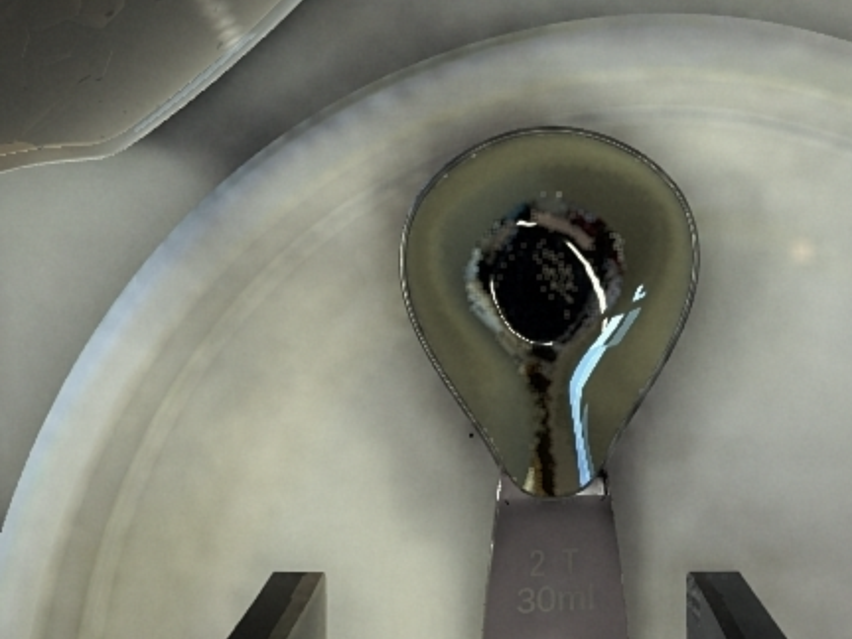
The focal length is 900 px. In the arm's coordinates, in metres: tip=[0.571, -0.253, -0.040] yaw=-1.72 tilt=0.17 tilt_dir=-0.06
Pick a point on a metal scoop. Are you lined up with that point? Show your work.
Metal scoop: at (551, 294)
Where the gripper would land: (509, 600)
Error right in the image ≈ 0.008 m
Error up in the image ≈ 0.051 m
Image right, in the arm's axes = (cos(yaw), sin(yaw)) = (cos(-1.72), sin(-1.72)) = (-0.149, -0.989)
Image up, in the arm's axes = (-sin(yaw), cos(yaw)) = (0.989, -0.149)
Move = error right × image right + error up × image up = 0.008 × (-0.149, -0.989) + 0.051 × (0.989, -0.149) = (0.049, -0.016) m
Target = tip + move = (0.571, -0.253) + (0.049, -0.016) = (0.620, -0.269) m
Distance to move = √(0.049² + (-0.016)²) = 0.052 m
Lined up (within 0.02 m)? 0.052 ≥ 0.02, so no
